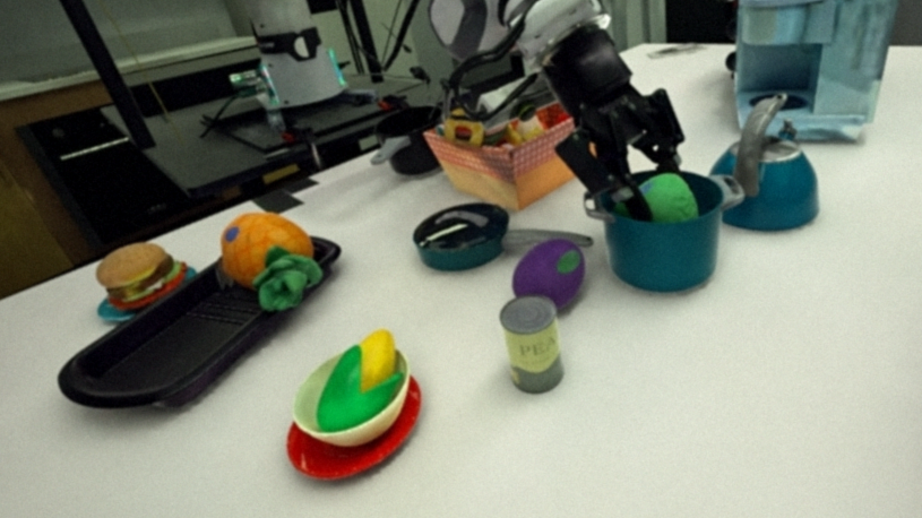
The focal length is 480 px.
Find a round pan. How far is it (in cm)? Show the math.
Position in the image: (441, 229)
Opposite edges: (415, 236), (509, 218)
Size in pixels = √((509 - 415)² + (236 - 218)²) = 96 px
Real size ≈ 11.0 cm
Depth = focal length · real size / size in pixels = 480 · 11.0 / 96 = 55.0 cm
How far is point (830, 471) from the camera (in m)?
0.29
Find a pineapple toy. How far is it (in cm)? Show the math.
Position in the image: (250, 244)
Opposite edges: (220, 238), (316, 282)
Size in pixels = √((316 - 220)² + (282 - 238)²) = 106 px
Real size ≈ 11.6 cm
Depth = focal length · real size / size in pixels = 480 · 11.6 / 106 = 52.5 cm
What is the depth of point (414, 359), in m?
0.42
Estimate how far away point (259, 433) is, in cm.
37.4
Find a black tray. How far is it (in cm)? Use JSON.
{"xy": [175, 351], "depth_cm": 47.4}
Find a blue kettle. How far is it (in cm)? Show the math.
Position in the image: (782, 203)
Opposite edges: (743, 129), (781, 230)
Size in pixels = √((781 - 743)² + (230 - 129)²) = 108 px
Real size ≈ 11.7 cm
Depth = focal length · real size / size in pixels = 480 · 11.7 / 108 = 52.0 cm
